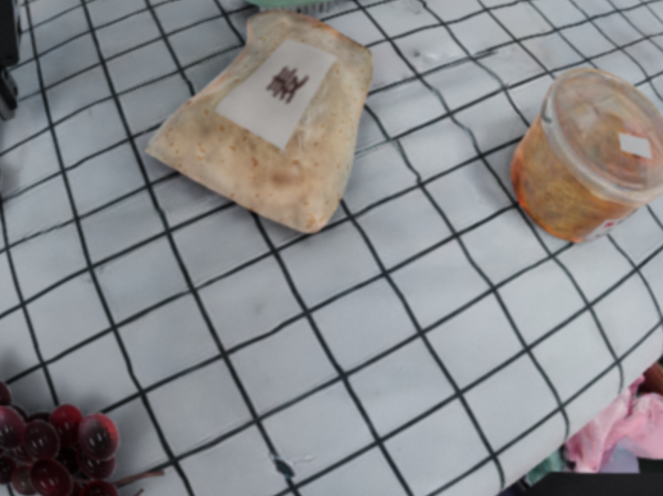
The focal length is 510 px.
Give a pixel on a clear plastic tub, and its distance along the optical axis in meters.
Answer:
(570, 203), 0.253 meters

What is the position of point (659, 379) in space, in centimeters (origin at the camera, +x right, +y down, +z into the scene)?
(49.6, 20.2, 63.9)

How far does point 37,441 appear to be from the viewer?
190mm

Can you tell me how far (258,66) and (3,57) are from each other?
14.7 centimetres

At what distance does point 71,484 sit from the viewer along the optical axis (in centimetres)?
19.3

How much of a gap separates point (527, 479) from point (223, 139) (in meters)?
0.588

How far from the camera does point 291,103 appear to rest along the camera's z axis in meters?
0.256

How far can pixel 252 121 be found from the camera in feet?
0.829

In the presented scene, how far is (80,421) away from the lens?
0.694 ft

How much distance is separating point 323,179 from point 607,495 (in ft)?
1.262

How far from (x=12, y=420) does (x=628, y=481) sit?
0.475 meters

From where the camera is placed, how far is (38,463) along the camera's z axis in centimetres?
18.8

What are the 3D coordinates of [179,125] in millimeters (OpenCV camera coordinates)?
(-83, -67, 264)

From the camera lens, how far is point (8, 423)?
189 millimetres

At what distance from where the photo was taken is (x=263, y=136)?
252 millimetres
